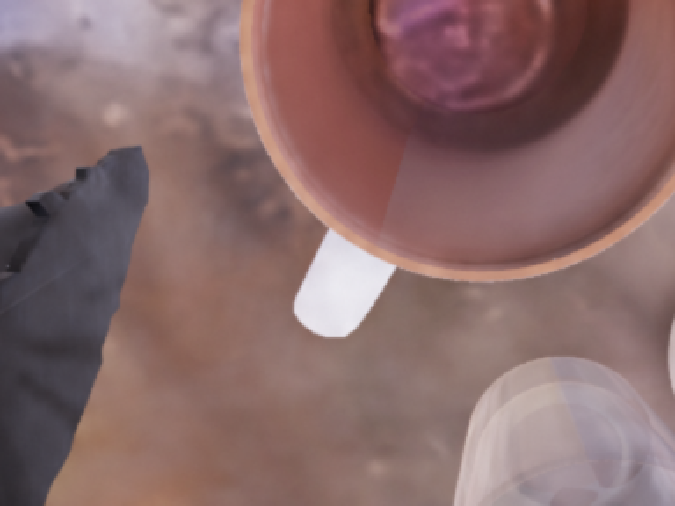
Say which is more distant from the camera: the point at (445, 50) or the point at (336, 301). the point at (445, 50)
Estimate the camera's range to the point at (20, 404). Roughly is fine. 3 inches
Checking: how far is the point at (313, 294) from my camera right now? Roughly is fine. 8 inches
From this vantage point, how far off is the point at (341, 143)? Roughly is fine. 8 inches
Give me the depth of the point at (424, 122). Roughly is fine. 10 inches
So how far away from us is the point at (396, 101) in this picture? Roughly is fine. 10 inches
